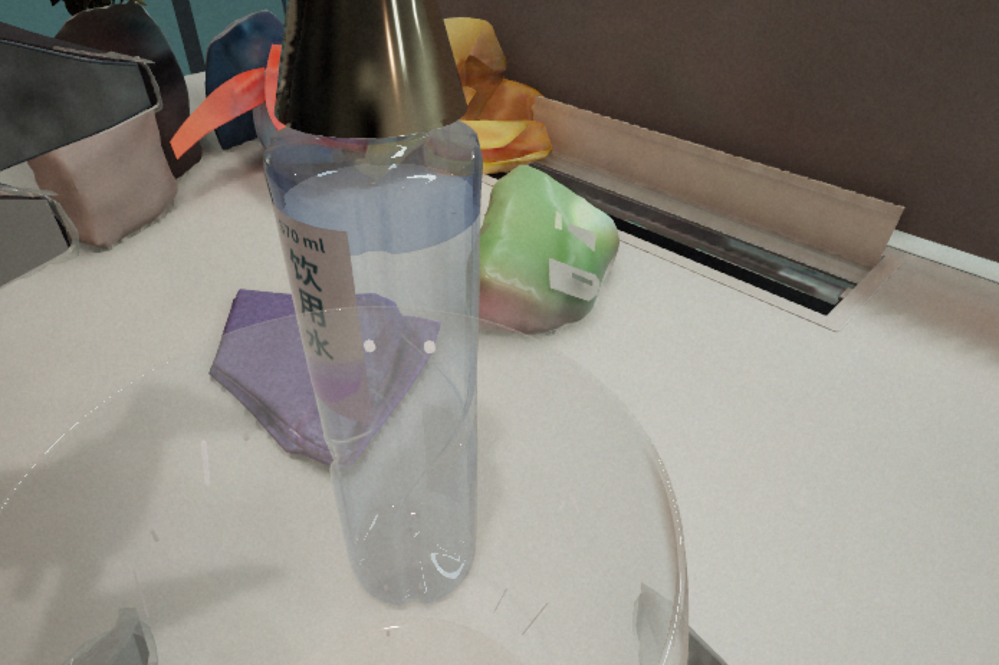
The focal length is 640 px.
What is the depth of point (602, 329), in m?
0.456
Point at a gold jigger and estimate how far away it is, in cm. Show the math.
Position in the image: (364, 66)
Edges: (281, 45), (449, 45)
Span in pixels = 449 - 281 = 168 px
Actual span ≈ 4.1 cm
Distance from the camera = focal length · actual span / span in pixels = 640 · 4.1 / 168 = 15.6 cm
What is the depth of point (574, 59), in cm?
66.9
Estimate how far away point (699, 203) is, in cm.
60.7
